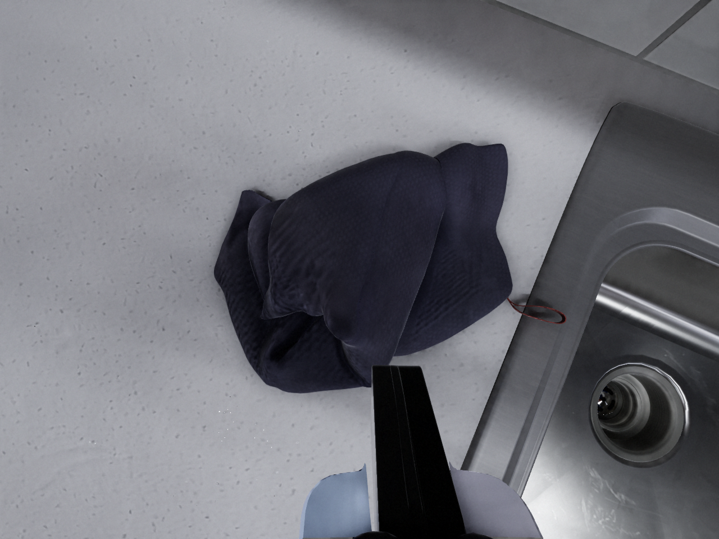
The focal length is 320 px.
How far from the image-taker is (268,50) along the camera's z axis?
0.860ft

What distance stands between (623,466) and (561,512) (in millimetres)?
88

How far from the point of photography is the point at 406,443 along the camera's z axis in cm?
5.7

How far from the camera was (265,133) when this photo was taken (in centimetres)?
25.6

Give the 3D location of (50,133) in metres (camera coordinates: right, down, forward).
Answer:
(-0.249, -0.110, 0.255)

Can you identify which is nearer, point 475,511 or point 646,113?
point 475,511

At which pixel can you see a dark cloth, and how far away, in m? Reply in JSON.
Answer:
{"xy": [397, 227], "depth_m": 0.194}

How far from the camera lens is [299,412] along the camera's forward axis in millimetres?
236

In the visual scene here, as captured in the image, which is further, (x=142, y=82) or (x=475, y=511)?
(x=142, y=82)

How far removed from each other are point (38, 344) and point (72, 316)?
0.103ft

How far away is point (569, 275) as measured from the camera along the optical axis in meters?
0.24

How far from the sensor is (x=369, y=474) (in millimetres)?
232

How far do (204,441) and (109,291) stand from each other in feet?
0.45

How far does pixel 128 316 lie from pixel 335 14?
296 mm

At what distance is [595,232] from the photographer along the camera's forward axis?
24.3 centimetres

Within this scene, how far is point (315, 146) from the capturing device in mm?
255

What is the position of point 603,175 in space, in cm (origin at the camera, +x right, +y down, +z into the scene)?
(19.1, -7.4, 24.7)

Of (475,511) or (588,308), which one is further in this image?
(588,308)
